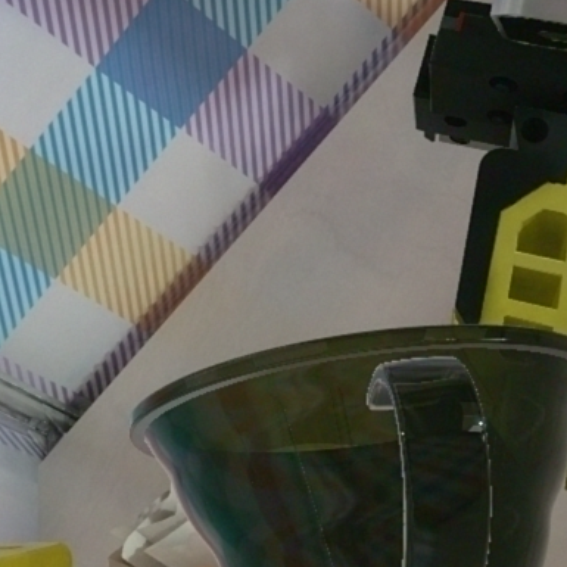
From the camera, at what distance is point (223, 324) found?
751 millimetres

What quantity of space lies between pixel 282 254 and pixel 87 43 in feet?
0.749

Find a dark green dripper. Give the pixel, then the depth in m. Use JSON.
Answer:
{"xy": [379, 466], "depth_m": 0.181}

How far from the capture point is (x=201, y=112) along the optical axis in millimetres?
822

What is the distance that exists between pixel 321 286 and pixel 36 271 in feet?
1.008

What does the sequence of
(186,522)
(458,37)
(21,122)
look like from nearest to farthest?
(458,37) < (186,522) < (21,122)

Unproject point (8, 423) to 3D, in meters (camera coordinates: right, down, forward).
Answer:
(-0.244, 0.123, 0.892)

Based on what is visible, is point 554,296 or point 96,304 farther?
point 96,304

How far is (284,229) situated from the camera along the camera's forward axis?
2.474ft

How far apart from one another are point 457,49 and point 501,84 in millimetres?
12

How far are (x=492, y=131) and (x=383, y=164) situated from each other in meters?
0.450

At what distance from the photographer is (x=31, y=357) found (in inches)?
35.62

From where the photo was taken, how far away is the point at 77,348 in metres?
0.911

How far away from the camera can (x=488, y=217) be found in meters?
0.208

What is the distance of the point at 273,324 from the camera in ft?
2.279

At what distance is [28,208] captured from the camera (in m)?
0.832

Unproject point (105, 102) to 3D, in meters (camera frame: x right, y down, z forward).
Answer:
(-0.144, -0.147, 0.800)

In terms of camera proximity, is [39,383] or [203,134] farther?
[39,383]
